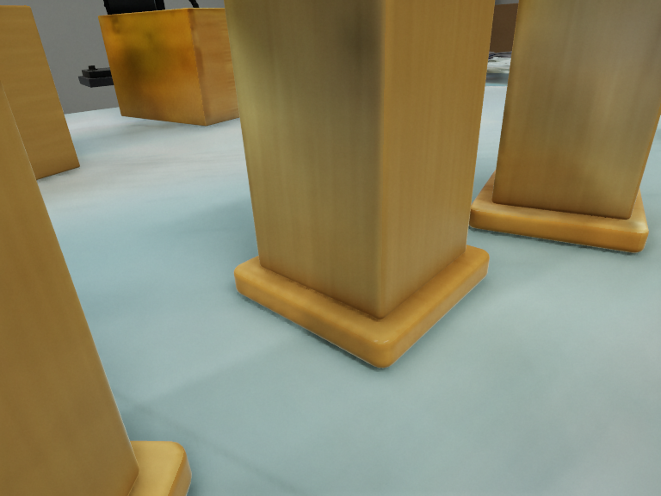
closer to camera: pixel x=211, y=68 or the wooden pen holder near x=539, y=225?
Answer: The wooden pen holder near x=539, y=225.
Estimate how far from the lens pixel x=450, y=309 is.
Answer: 114 mm.
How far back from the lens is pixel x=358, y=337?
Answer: 97 mm.
